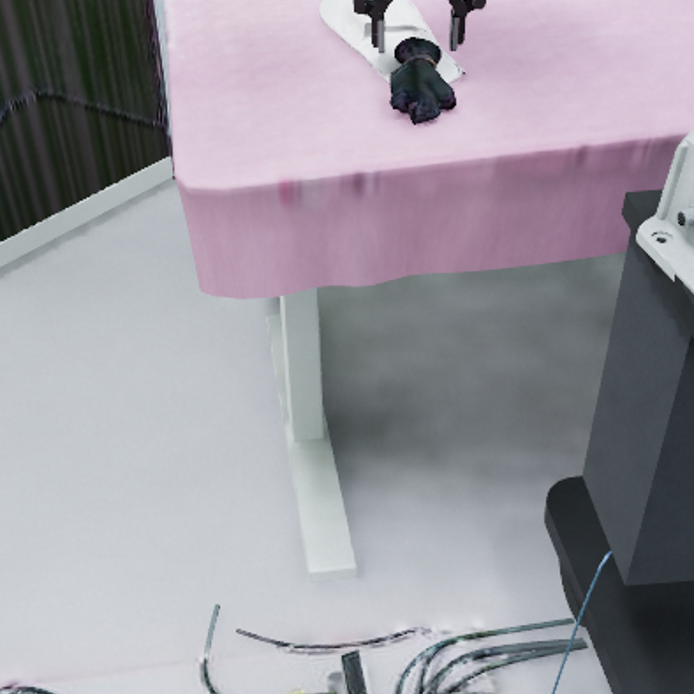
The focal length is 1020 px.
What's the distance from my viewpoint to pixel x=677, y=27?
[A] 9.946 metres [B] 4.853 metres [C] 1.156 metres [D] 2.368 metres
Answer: C
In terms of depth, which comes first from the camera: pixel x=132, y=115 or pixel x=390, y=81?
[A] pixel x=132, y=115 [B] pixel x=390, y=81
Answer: B
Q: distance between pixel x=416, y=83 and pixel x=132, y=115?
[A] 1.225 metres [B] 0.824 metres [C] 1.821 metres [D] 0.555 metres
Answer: A
